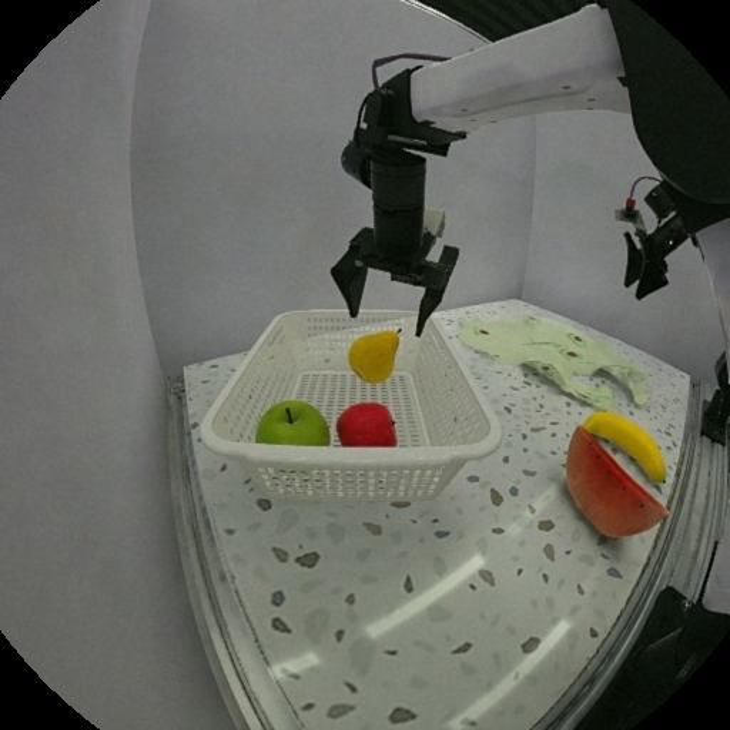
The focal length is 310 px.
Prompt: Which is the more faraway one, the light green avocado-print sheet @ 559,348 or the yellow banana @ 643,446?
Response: light green avocado-print sheet

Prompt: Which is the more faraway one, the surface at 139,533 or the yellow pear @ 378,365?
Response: yellow pear @ 378,365

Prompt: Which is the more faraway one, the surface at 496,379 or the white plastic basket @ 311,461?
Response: surface at 496,379

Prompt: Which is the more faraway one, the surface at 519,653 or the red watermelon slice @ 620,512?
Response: red watermelon slice @ 620,512

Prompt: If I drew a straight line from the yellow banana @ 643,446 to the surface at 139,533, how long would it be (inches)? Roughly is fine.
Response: 23

